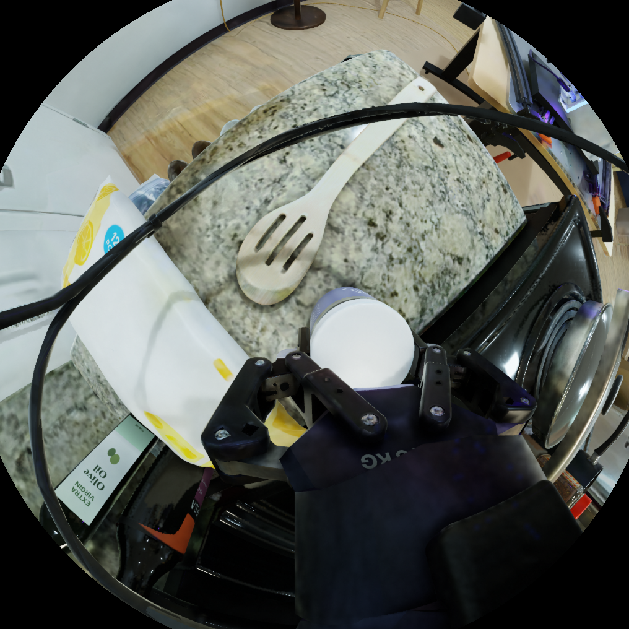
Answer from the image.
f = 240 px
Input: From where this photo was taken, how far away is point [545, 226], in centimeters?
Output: 15.9 cm
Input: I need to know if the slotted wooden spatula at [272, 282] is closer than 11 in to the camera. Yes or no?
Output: yes
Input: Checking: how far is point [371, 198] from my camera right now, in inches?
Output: 7.6 in
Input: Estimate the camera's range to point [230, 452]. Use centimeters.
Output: 6.5 cm
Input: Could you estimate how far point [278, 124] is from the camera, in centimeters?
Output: 17.3 cm
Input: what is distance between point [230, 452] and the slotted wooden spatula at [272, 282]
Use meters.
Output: 0.149 m
